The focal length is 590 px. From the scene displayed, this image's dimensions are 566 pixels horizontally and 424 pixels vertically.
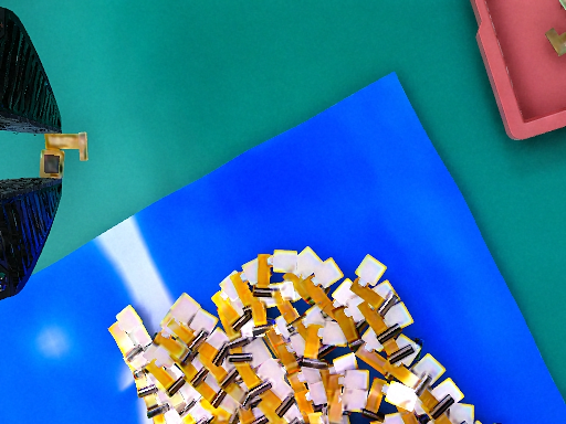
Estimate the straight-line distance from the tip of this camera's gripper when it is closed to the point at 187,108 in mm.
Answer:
51

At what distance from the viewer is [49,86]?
17.6cm

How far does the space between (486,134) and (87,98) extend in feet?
0.478

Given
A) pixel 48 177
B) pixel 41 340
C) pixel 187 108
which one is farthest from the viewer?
pixel 41 340

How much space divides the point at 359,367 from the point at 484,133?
0.091 m

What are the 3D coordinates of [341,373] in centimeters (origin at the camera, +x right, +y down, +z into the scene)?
(2.0, 5.7, 20.6)

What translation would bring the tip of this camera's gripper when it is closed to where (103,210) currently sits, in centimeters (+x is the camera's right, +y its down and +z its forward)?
(0.8, 1.8, 3.3)

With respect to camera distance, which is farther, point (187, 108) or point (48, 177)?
point (187, 108)

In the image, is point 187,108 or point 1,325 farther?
point 1,325

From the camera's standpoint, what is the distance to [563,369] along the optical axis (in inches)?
7.64

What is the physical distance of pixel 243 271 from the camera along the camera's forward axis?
211 millimetres

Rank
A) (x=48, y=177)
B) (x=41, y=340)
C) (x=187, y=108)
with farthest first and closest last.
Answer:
(x=41, y=340) → (x=187, y=108) → (x=48, y=177)

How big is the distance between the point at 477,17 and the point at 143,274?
148 mm

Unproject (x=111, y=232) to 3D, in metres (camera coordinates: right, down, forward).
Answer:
(-0.066, 0.008, 0.226)

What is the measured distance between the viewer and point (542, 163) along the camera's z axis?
0.190 m

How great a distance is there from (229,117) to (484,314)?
0.111m

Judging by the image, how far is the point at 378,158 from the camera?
19.9 cm

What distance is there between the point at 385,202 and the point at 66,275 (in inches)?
5.00

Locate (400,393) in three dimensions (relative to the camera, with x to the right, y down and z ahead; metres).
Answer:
(0.041, 0.063, 0.203)

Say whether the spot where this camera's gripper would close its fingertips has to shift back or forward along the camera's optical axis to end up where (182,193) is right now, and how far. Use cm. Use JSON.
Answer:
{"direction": "forward", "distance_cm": 2.2}

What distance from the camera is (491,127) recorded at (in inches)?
7.58

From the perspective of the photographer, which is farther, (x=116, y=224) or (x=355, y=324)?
(x=116, y=224)

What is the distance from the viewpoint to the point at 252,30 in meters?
0.208

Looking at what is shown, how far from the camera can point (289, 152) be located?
20.6 cm

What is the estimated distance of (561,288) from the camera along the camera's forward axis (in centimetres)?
19.2

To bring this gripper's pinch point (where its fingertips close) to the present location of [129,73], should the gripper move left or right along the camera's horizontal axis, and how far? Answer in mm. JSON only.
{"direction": "right", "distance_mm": 20}

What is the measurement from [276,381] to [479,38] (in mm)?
134
